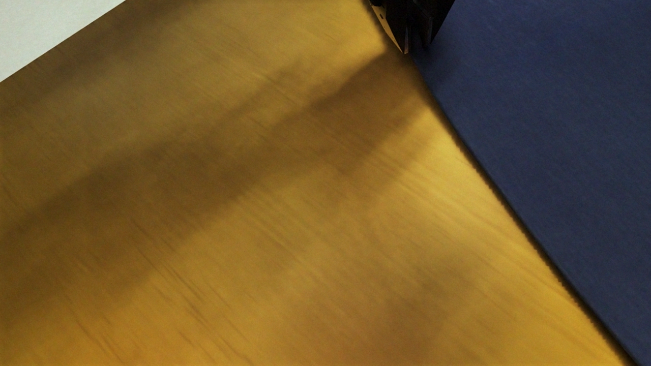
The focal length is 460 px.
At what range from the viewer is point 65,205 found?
283 millimetres

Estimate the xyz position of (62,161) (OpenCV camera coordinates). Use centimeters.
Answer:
(-17.1, -1.4, 30.0)

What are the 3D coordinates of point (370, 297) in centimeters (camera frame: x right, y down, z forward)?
(2.4, 6.0, 24.2)

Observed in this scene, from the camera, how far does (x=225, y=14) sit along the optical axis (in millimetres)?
360

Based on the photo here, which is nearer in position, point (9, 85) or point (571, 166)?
point (571, 166)

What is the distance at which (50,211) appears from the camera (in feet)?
0.924

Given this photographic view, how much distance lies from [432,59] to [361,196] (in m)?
0.109

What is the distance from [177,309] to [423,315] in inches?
5.11

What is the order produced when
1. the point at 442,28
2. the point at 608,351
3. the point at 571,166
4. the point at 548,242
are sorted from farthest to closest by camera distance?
the point at 442,28 > the point at 571,166 > the point at 548,242 > the point at 608,351

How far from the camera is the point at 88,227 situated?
0.900 feet

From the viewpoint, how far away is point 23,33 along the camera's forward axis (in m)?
1.499

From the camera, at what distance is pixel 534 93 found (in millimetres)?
293

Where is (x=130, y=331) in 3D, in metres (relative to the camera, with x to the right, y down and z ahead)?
(-0.102, 0.078, 0.242)

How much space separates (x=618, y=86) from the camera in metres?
0.290

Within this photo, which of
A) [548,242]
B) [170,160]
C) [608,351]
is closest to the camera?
[608,351]

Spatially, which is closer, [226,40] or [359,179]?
[359,179]

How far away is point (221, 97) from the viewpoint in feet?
1.043

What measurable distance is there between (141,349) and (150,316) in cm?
1.7

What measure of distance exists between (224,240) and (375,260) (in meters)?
0.087

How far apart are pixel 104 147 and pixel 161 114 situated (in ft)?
0.139

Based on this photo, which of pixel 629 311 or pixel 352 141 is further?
pixel 352 141

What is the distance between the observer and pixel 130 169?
0.293m

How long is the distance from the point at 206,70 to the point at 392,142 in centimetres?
14.6
